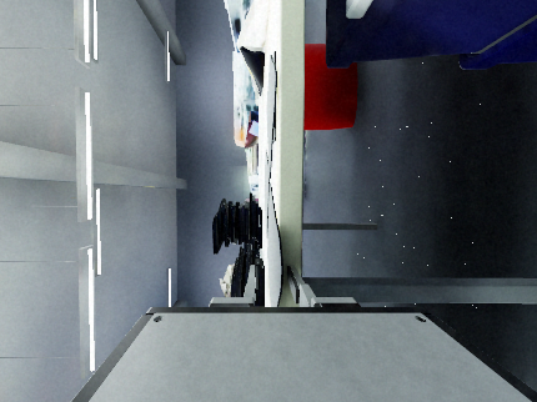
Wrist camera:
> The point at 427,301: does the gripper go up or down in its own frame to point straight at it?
down
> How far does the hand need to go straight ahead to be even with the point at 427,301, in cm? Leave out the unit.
20.1
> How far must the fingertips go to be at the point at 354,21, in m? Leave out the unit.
0.350
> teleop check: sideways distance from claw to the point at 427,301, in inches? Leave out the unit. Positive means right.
13.3
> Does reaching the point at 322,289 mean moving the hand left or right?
right
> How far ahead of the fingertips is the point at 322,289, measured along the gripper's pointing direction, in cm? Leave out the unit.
20.3
